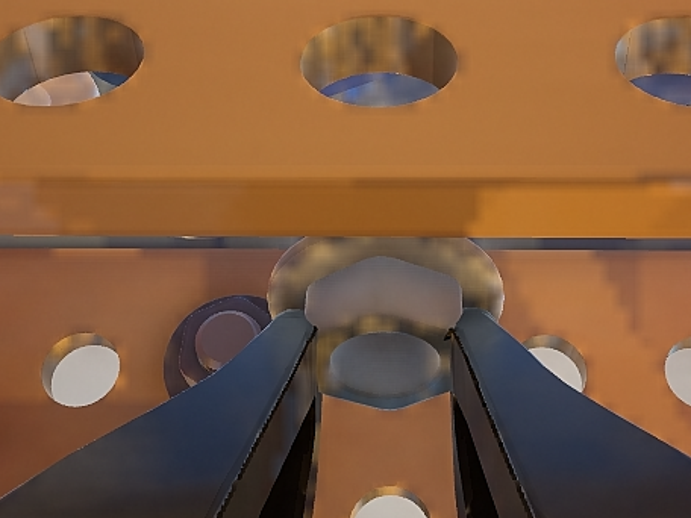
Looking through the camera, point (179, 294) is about 25.2 centimeters away.
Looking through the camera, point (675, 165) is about 10.5 centimeters away.
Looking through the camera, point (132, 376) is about 24.4 centimeters away.
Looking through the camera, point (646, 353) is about 24.0 centimeters away.
